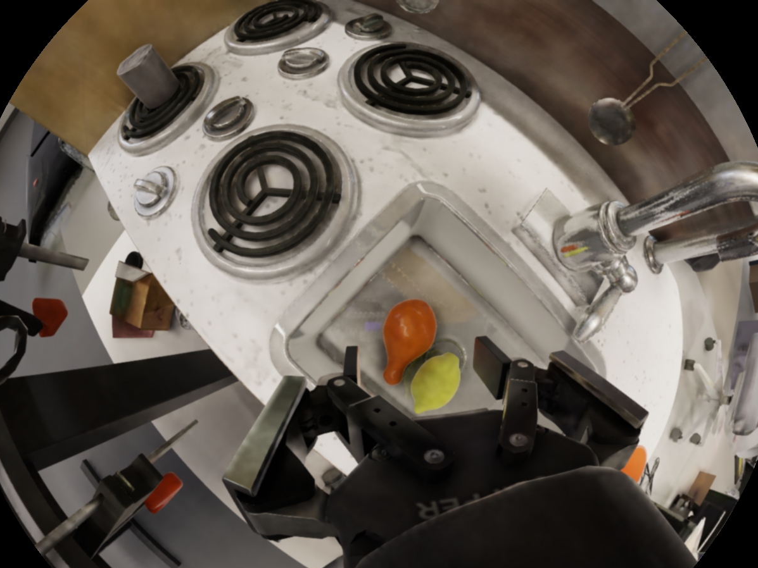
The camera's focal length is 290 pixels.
Q1. The spot at pixel column 453, row 275: left or right of the hand?
A1. Right, judging by the image.

Q2. The dark grey cylinder located at column 151, row 83: left or right of the hand?
A2. Left, judging by the image.

Q3. The lemon: left or right of the hand?
A3. Right, judging by the image.

Q4. The hanging utensil located at column 603, row 115: left or right of the hand?
A4. Right, judging by the image.

